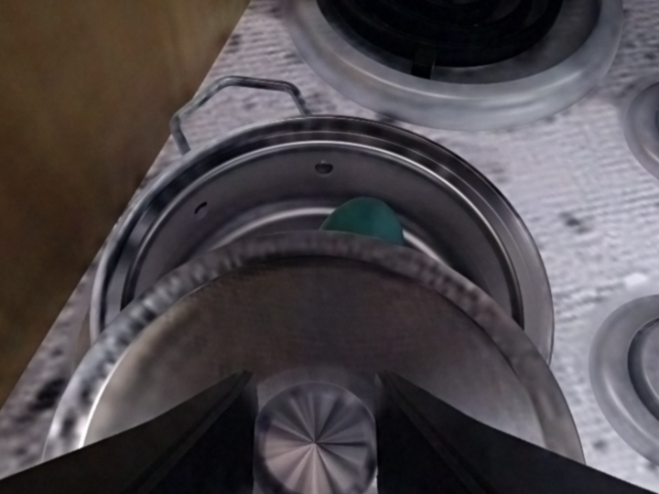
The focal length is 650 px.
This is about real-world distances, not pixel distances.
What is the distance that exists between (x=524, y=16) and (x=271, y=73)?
9.6 cm

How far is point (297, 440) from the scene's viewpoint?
0.099m

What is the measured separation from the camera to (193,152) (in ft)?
0.534

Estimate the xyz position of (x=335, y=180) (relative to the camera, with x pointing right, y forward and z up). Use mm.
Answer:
(2, 186, 19)

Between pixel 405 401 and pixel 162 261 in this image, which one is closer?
pixel 405 401

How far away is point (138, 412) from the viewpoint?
0.377ft

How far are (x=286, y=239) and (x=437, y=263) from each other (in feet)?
0.102

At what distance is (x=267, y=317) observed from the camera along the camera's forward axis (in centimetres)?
12.3

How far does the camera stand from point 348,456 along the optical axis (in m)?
0.098

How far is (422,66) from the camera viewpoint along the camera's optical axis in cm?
22.8

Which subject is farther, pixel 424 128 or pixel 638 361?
pixel 424 128

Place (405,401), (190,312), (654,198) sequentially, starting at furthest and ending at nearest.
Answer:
(654,198)
(190,312)
(405,401)

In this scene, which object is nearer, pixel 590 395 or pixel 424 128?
pixel 590 395

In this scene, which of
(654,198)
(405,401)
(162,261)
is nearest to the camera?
(405,401)

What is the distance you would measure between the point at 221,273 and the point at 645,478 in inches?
5.03

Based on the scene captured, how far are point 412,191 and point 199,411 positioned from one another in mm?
118

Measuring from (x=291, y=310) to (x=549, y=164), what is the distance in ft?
0.457

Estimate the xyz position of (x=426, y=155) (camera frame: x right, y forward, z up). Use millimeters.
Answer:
(25, 168, 23)

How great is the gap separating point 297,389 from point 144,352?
0.114ft

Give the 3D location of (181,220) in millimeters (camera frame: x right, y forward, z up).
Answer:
(-38, 167, 7)

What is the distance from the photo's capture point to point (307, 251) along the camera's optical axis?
0.133 m

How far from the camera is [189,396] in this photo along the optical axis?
115mm

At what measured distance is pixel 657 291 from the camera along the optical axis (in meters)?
0.203
